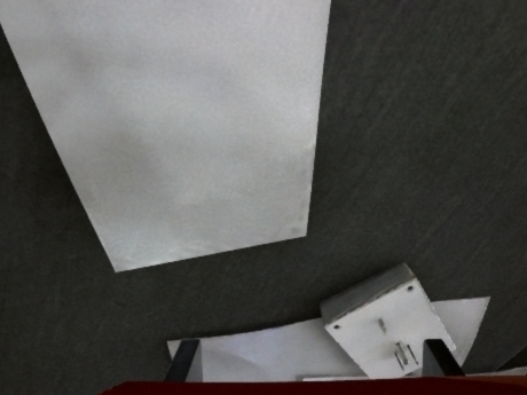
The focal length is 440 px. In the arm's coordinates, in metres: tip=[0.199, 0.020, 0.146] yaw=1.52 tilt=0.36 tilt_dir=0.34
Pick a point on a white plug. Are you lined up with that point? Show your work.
White plug: at (383, 345)
Going straight down, the gripper lands at: (276, 206)
Gap right in the image ~ 0.089 m
Gap up in the image ~ -0.152 m
Image right, in the arm's axes = (cos(yaw), sin(yaw)) = (cos(1.52), sin(1.52)) = (0.051, 0.999)
Image up, in the arm's axes = (-sin(yaw), cos(yaw)) = (-0.999, 0.051)
Move = gap right * image right + gap up * image up = 0.089 * (0.051, 0.999) + (-0.152) * (-0.999, 0.051) = (0.156, 0.081) m
Target = tip + move = (0.199, 0.020) + (0.156, 0.081) = (0.355, 0.101) m
Distance to move = sqrt(0.156**2 + 0.081**2) = 0.176 m
Lined up (within 0.02 m)? 0.176 >= 0.02, so no
